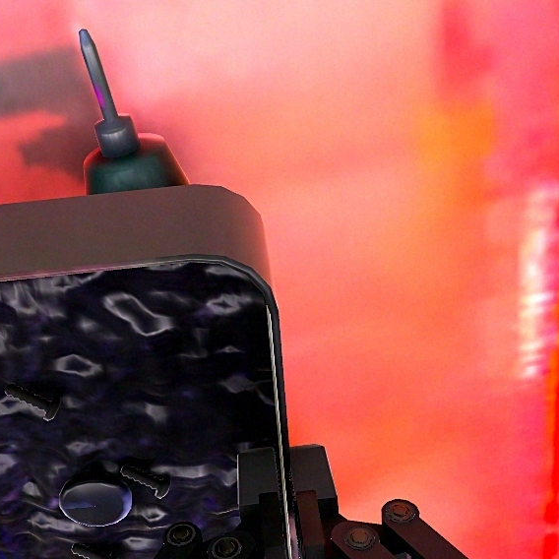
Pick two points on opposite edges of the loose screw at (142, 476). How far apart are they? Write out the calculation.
Actual size ≈ 1.2 cm
Edges: (122, 466), (169, 489)
Size in the image = √((169 - 122)² + (489 - 466)²) = 52 px
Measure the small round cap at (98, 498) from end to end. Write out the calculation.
Actual size ≈ 1.7 cm
Edges: (59, 498), (131, 498)
Size in the image = 131 - 59 = 72 px
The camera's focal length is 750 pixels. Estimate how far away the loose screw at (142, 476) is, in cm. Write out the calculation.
Depth = focal length · actual size / size in the image = 750 · 1.2 / 52 = 17.3 cm
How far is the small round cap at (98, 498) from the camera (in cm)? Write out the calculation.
Depth = focal length · actual size / size in the image = 750 · 1.7 / 72 = 17.7 cm
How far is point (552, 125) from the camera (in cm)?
25.4
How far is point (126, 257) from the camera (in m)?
0.13
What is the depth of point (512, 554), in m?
0.38
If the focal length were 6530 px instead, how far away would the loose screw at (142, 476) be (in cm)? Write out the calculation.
Depth = focal length · actual size / size in the image = 6530 · 1.2 / 52 = 150.7 cm
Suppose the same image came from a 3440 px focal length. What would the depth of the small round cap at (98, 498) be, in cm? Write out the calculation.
Depth = focal length · actual size / size in the image = 3440 · 1.7 / 72 = 81.2 cm
